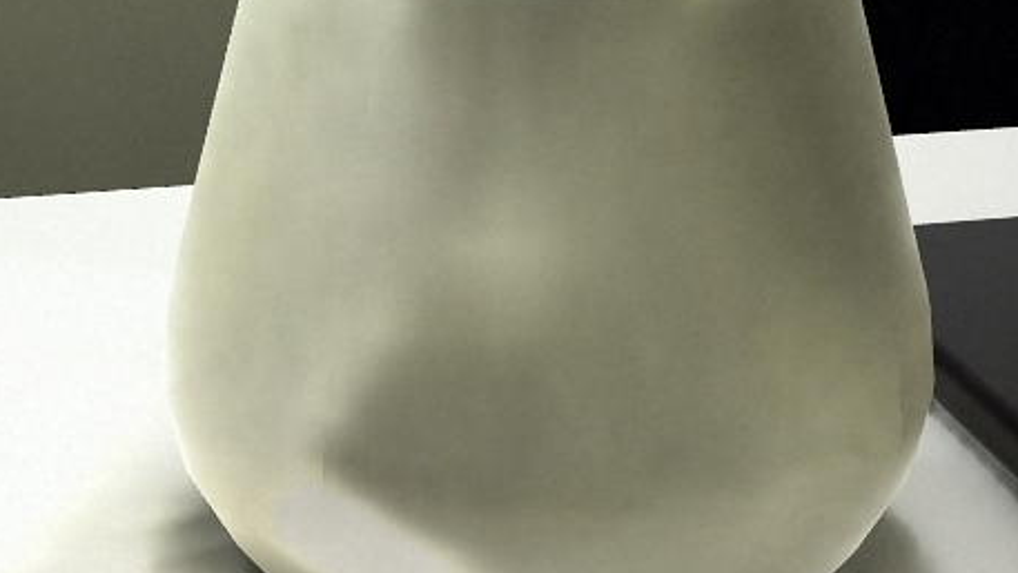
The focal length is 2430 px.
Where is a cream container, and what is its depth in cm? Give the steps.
Pixel: (495, 128)
Edges: (176, 263), (919, 263)
Span in the image = 919 - 176 = 743 px
Physical span: about 11.1 cm
Depth = focal length * physical span / span in the image = 2430 * 11.1 / 743 = 36.3 cm
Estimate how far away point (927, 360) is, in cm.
37.3
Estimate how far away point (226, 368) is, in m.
0.357
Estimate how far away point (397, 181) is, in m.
0.336
